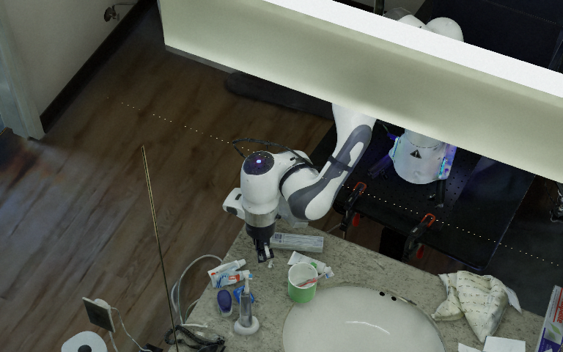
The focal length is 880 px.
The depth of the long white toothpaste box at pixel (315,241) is 2.4 m.
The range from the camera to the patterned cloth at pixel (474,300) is 2.2 m.
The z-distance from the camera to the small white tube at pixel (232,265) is 2.3 m.
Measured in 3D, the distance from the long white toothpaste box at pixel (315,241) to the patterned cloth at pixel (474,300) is 0.4 m.
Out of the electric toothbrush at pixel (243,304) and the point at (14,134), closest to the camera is the electric toothbrush at pixel (243,304).
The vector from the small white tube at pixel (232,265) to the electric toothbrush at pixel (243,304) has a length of 0.2 m.
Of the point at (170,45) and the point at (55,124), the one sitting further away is the point at (55,124).
